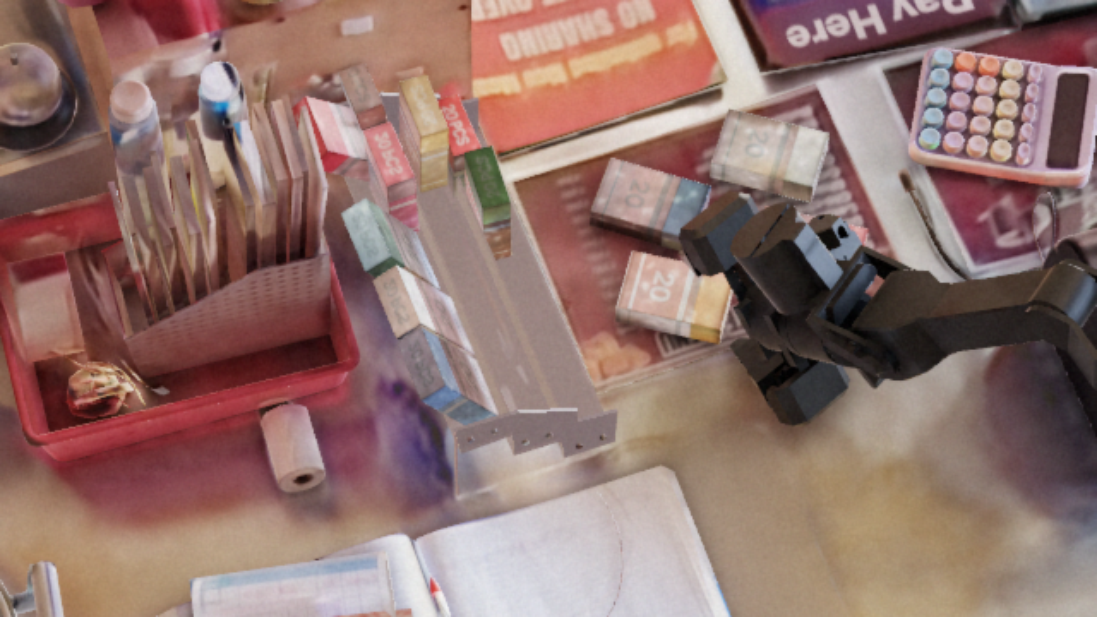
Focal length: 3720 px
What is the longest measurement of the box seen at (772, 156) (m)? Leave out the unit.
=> 0.09
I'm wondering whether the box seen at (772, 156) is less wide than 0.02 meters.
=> No.
